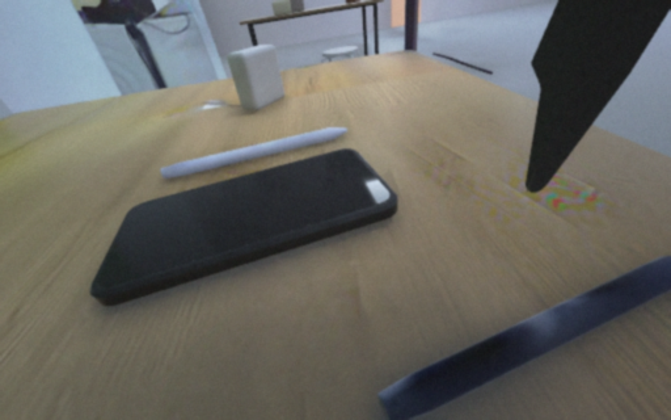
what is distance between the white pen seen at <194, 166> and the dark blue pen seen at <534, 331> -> Just about 24.4 centimeters.
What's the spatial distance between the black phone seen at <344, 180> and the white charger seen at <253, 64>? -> Roughly 24.1 centimeters in a straight line.
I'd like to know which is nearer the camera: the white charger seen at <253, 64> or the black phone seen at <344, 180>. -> That's the black phone.
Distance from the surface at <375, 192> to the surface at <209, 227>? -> That's roughly 9.6 centimeters.
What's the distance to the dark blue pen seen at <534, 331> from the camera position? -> Depth: 9.3 centimeters.
